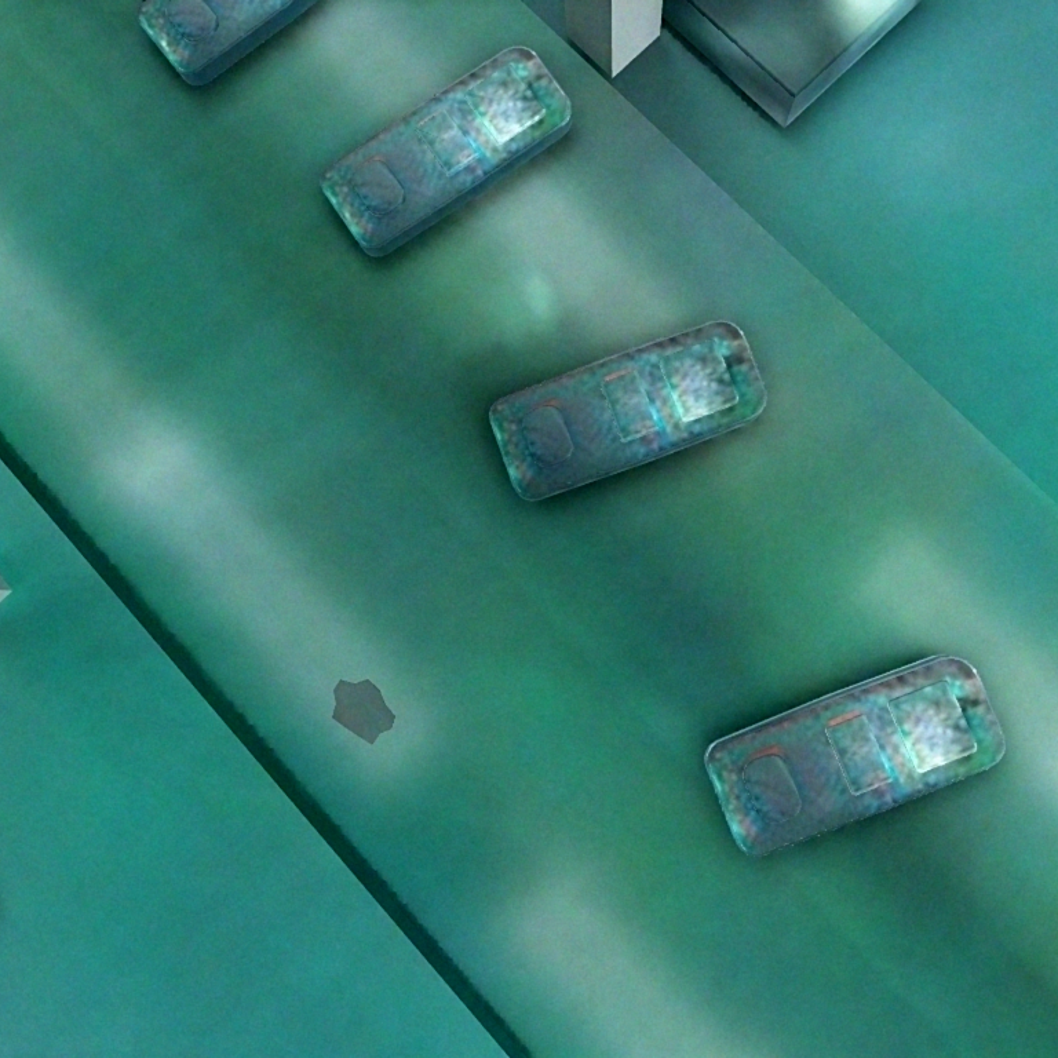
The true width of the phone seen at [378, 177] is 49 mm.
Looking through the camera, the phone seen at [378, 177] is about 317 mm away.
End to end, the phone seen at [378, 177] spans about 116 mm.
